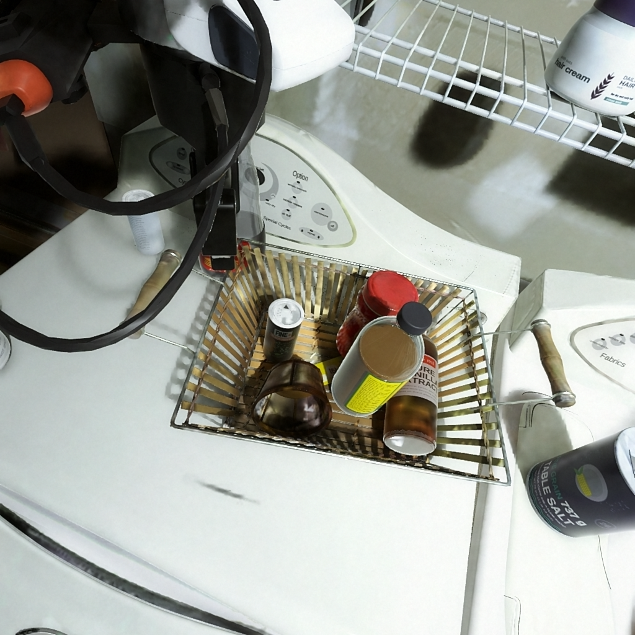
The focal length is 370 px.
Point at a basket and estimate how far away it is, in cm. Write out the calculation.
Location: (546, 350)
Edge pixels: (202, 332), (574, 398)
Size in the image = √((574 - 202)² + (398 - 332)²) = 378 px
Actual size ≈ 39.2 cm
Depth = focal length · actual size / size in the image = 370 · 39.2 / 378 = 38.4 cm
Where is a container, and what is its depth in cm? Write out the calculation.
Location: (361, 391)
Edge pixels: (350, 348), (401, 387)
Size in the image = √((401 - 350)² + (387 - 348)²) = 64 px
Actual size ≈ 6.6 cm
Depth = focal length · actual size / size in the image = 370 · 6.6 / 64 = 38.2 cm
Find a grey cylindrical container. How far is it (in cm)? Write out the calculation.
Location: (154, 242)
Edge pixels: (133, 236), (161, 230)
Size in the image = √((161 - 133)² + (236 - 230)²) = 29 px
Actual size ≈ 4.1 cm
Depth = focal length · actual size / size in the image = 370 · 4.1 / 29 = 52.3 cm
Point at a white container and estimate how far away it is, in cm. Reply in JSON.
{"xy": [593, 82], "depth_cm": 35.7}
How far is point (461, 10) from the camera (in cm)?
55.2
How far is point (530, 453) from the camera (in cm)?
47.7
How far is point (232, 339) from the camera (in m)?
0.441
